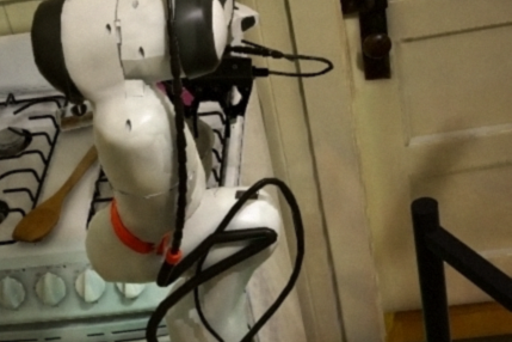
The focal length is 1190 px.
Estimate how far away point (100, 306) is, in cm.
201.1
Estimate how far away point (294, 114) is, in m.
2.521
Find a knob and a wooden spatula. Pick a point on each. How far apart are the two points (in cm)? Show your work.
Knob: pixel (10, 289), depth ≈ 200.3 cm
Wooden spatula: pixel (37, 226), depth ≈ 204.8 cm
Difference in the image plane ≈ 11.4 cm
Depth difference = 204.8 - 200.3 = 4.5 cm
Total distance = √(difference in the image plane² + depth difference²) = √(11.4² + 4.5²) = 12.3 cm
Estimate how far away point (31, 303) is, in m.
2.028
